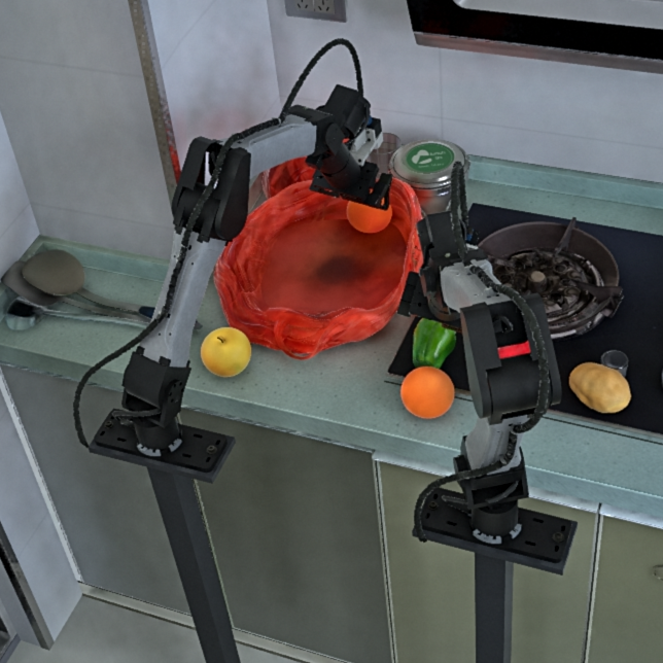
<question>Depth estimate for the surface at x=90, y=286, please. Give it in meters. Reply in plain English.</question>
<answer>It's 2.17 m away.</answer>
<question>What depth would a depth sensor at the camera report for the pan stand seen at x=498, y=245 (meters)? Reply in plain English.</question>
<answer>Maybe 2.07 m.</answer>
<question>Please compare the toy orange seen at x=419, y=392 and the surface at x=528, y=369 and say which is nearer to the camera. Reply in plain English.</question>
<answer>The surface at x=528, y=369 is closest.</answer>
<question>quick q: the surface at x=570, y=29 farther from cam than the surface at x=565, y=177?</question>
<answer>nope</answer>
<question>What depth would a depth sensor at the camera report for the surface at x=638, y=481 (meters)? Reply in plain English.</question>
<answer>The depth is 1.76 m.</answer>
